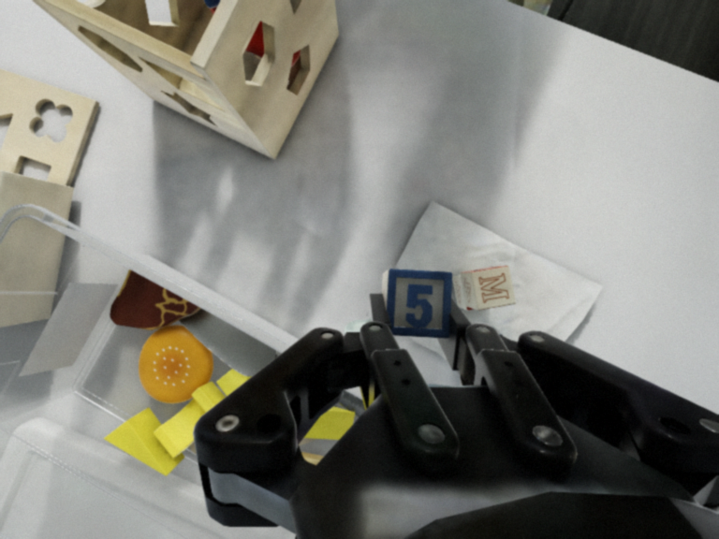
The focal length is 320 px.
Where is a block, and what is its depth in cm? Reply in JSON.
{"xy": [427, 293], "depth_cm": 14.6}
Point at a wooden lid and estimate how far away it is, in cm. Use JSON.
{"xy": [67, 154], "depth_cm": 31.9}
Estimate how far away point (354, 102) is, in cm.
32.1
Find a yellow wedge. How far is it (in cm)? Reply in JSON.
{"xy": [145, 443], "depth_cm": 28.7}
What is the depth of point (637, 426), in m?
0.085
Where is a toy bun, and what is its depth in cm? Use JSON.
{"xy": [169, 354], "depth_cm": 29.8}
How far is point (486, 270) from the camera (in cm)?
24.8
